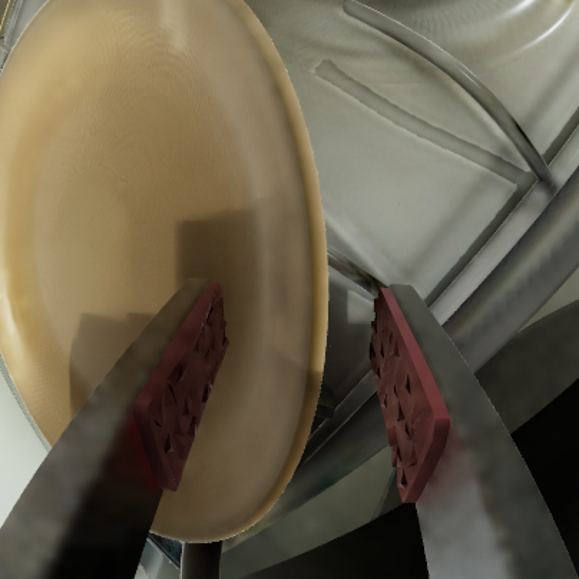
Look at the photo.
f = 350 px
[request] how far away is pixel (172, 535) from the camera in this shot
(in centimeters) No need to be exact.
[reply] Around 11 centimeters
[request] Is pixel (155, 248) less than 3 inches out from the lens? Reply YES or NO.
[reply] NO
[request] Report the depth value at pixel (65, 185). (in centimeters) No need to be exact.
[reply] Around 14 centimeters
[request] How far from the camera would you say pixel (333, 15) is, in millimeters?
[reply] Around 90 millimeters
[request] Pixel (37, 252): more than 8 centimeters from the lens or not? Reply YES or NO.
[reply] YES
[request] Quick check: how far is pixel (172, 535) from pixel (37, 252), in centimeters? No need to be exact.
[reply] Around 17 centimeters
